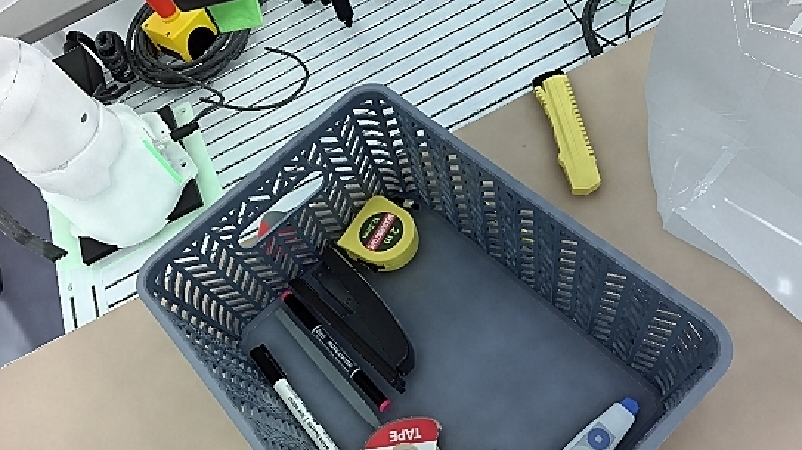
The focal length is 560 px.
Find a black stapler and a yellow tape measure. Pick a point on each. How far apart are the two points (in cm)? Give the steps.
Black stapler: pixel (368, 326), depth: about 42.5 cm
Yellow tape measure: pixel (381, 245), depth: about 46.1 cm
Gap in the image plane: about 6.4 cm
Depth gap = 46.1 - 42.5 = 3.6 cm
Straight-line distance = sqrt(gap in the image plane^2 + depth gap^2) = sqrt(6.4^2 + 3.6^2) = 7.3 cm
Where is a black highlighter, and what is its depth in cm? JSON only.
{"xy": [367, 387], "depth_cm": 42.2}
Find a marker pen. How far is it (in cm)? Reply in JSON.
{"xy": [302, 415], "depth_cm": 42.0}
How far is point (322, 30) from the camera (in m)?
0.845
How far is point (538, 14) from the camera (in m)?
0.758
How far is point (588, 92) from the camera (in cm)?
51.7
